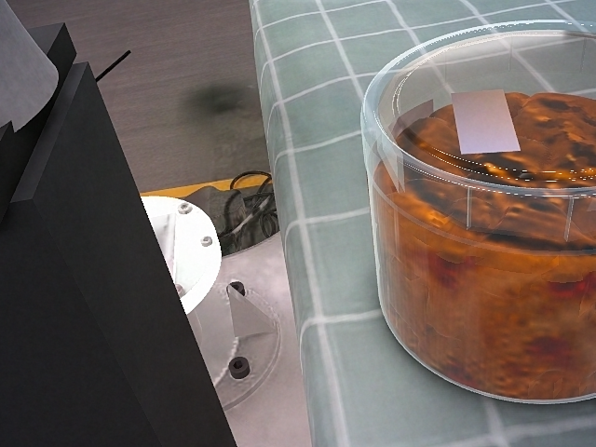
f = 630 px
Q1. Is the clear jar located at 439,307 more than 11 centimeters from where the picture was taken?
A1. Yep

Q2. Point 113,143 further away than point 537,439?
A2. Yep

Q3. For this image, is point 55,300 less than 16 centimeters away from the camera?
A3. Nope

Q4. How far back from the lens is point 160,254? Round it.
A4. I'd say 47 centimeters.

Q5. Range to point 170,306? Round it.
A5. That's 47 centimeters.

